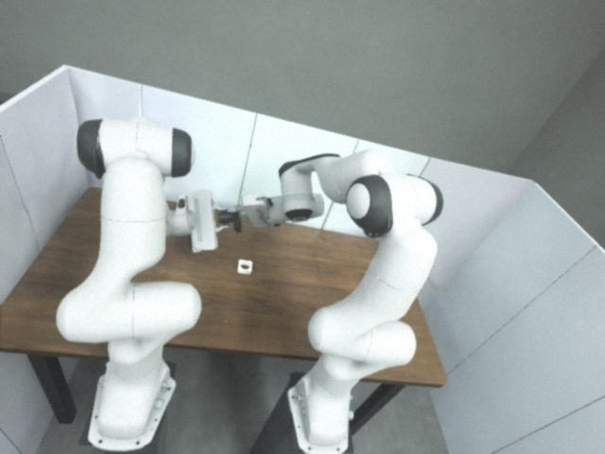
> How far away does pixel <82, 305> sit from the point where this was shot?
Roughly 0.61 m
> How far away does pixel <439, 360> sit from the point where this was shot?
Roughly 1.22 m
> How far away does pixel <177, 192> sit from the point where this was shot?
Roughly 1.43 m
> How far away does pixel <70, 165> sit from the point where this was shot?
Roughly 1.21 m
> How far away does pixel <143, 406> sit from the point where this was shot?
Roughly 0.78 m
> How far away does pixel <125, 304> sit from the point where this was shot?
Roughly 0.63 m
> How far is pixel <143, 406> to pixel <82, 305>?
Roughly 0.33 m
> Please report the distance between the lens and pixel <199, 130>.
Roughly 1.25 m
